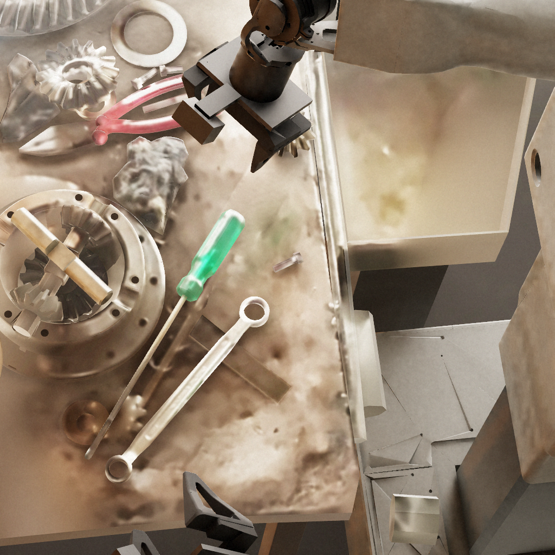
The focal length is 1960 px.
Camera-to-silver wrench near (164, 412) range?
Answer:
2.0 m
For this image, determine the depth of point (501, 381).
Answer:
2.6 m
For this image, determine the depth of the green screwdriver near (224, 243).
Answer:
2.1 m
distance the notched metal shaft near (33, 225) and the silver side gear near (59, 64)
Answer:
0.2 m
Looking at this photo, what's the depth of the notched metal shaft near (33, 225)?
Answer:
2.0 m
